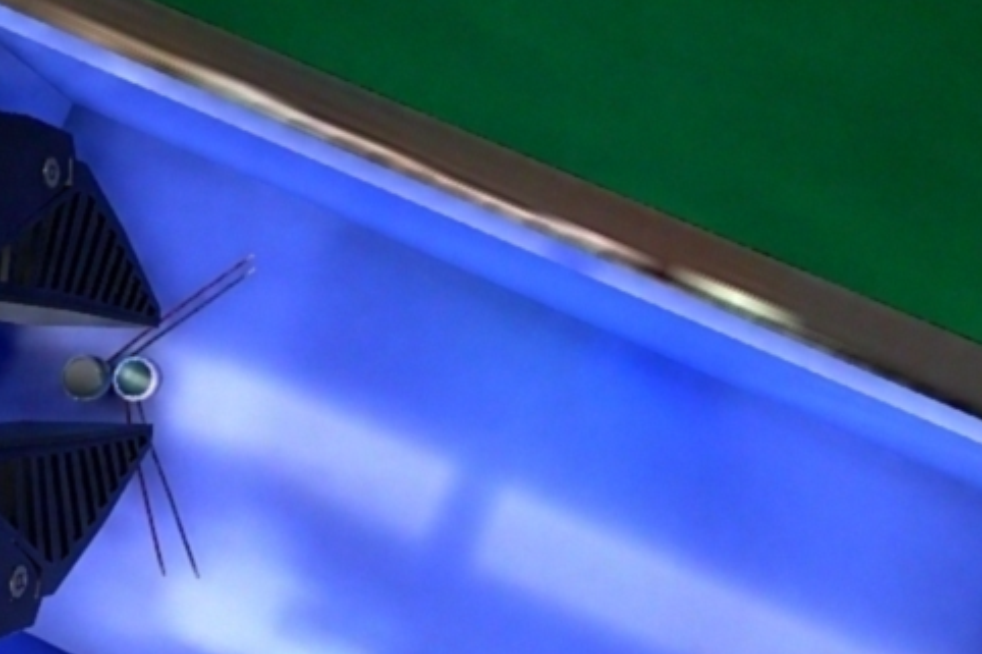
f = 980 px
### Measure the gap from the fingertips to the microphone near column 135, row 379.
1 cm

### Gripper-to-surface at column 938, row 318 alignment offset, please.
right by 18 cm and up by 1 cm

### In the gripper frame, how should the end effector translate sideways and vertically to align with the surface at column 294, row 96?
right by 4 cm and up by 6 cm

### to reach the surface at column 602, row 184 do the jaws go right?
yes

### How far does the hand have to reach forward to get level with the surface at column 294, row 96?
2 cm

